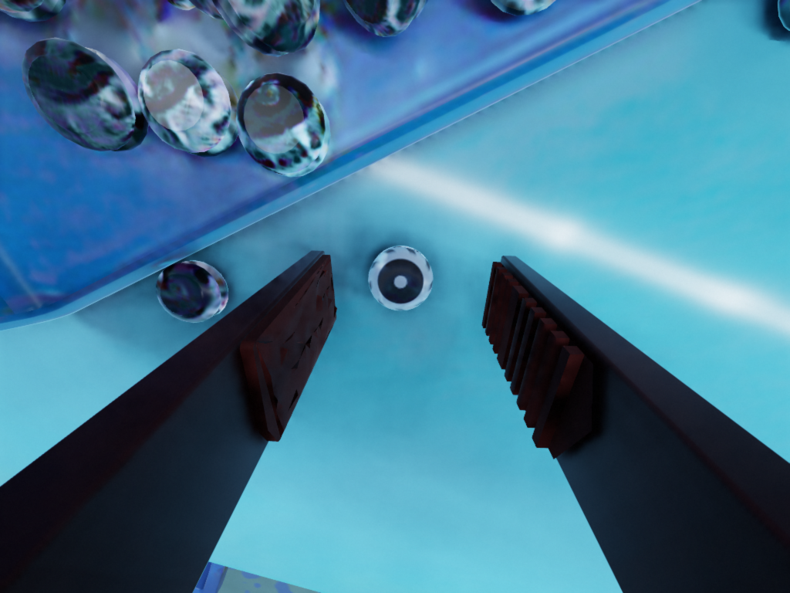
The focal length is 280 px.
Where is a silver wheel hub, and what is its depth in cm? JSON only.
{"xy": [393, 273], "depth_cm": 9.2}
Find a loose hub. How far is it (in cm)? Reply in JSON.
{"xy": [280, 120], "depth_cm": 6.6}
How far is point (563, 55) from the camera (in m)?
0.073
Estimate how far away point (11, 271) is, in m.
0.090
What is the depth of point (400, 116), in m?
0.075
